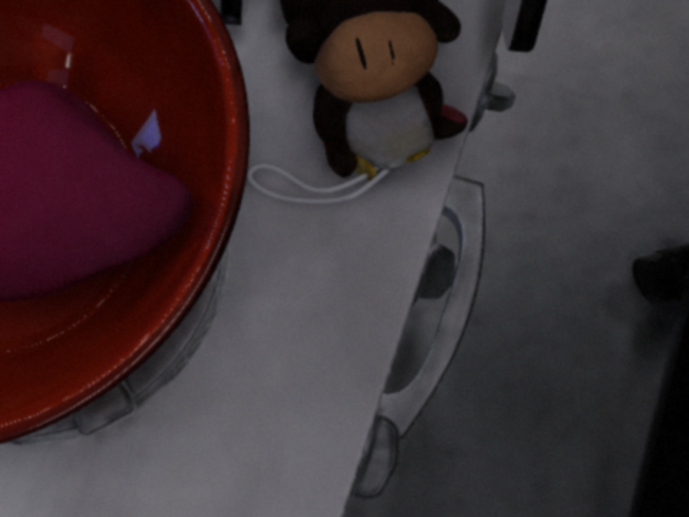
The estimated distance from the pink plush beet at (23, 155) to the grey door handle at (467, 282) is 235 mm.
The estimated distance from the spot at pixel (65, 19) to the spot at pixel (154, 427) is 128 mm.
The estimated distance from the spot at pixel (129, 9) to the spot at pixel (27, 2) is 36 mm.
The estimated distance from the spot at pixel (280, 190) to the spot at pixel (216, 194) is 76 mm.
Checking the grey door handle at (467, 282) against the spot at pixel (27, 2), the one with less depth is the spot at pixel (27, 2).
